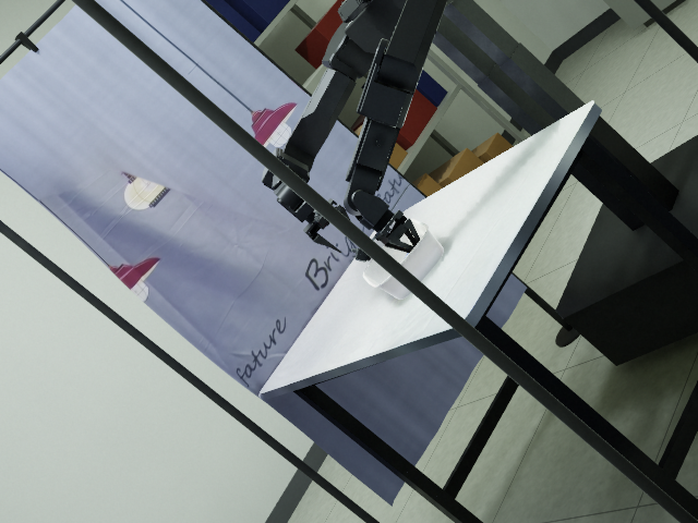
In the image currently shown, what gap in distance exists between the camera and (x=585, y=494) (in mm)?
2714

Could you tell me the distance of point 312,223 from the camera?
2.530 metres

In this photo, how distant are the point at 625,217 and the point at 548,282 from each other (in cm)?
101.8

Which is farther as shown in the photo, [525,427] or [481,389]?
[481,389]

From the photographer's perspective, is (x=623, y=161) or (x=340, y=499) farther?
(x=340, y=499)

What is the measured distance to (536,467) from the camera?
9.905 ft

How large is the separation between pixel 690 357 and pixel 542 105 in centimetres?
75.6

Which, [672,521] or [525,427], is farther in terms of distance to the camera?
[525,427]

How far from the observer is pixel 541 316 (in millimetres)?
3751

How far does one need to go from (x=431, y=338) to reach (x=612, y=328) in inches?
37.95

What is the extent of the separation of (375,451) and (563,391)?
2.892 ft

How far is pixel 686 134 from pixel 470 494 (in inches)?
60.91

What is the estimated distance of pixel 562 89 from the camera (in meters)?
2.788

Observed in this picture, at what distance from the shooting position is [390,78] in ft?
7.507

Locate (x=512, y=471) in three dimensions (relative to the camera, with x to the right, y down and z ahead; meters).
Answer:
(0.475, 0.612, 3.123)

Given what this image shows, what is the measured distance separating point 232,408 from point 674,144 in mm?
1945

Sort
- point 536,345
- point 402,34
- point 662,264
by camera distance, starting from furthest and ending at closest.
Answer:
point 536,345 > point 662,264 > point 402,34

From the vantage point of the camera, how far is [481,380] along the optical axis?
3.789 metres

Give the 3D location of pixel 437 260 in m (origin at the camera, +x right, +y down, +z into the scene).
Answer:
(0.196, -0.001, 2.365)

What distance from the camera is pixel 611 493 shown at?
2.620 metres

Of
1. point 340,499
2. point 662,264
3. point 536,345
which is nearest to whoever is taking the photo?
point 662,264

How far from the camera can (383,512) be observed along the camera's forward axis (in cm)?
368.3

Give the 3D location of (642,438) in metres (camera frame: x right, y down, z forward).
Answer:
(0.734, 0.443, 2.675)
